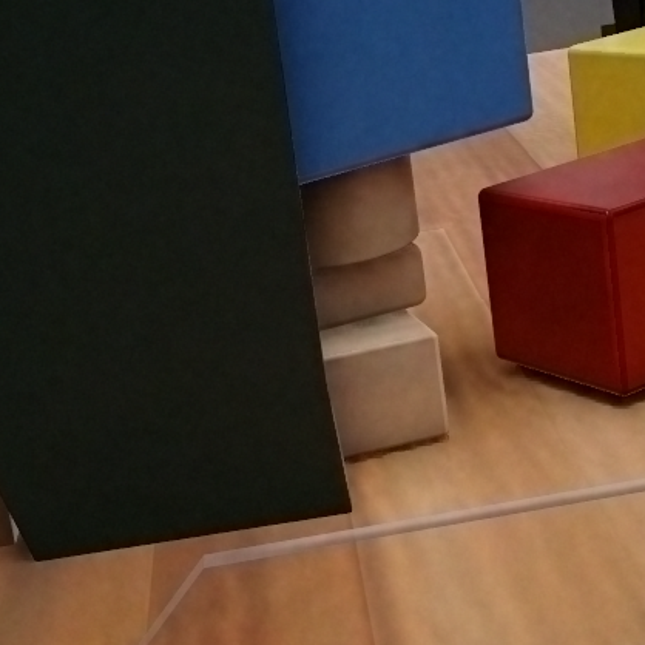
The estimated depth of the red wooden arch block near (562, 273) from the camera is 25 centimeters.
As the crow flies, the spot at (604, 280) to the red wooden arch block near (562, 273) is 1 centimeter.
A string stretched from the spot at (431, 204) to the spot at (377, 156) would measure 15 centimeters.
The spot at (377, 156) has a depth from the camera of 23 centimeters.
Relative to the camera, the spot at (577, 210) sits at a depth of 24 centimeters.
